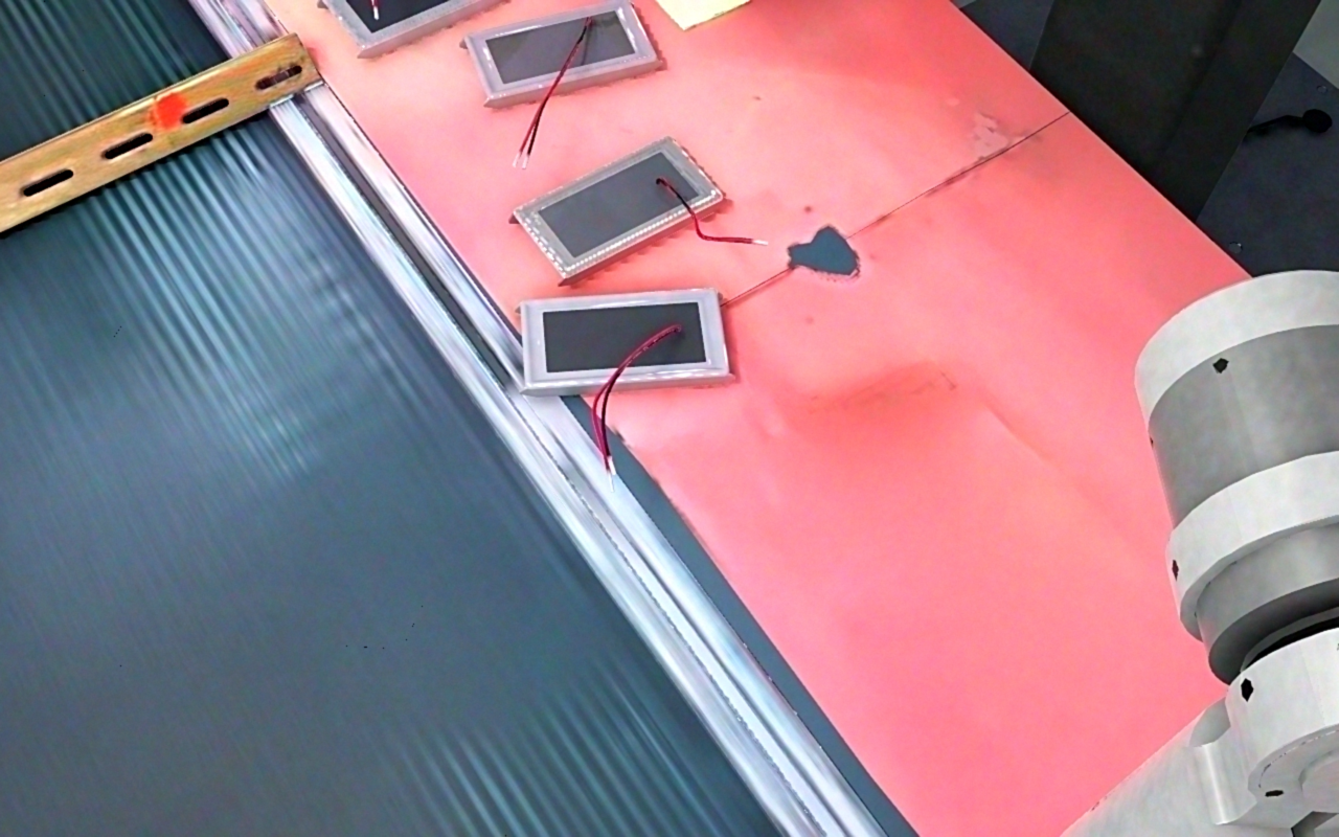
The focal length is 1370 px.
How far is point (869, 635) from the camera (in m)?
0.682
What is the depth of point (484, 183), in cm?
82.5
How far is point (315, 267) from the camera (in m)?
0.795
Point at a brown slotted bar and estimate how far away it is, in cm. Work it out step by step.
Location: (181, 96)
Edge pixels: (135, 101), (161, 157)
Size in pixels = √((161 - 135)² + (157 - 101)²) = 62 px
Physical size ≈ 3.6 cm
Depth = focal length · physical size / size in pixels = 1370 · 3.6 / 62 = 79.5 cm
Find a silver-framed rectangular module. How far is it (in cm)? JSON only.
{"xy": [584, 210], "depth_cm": 79.7}
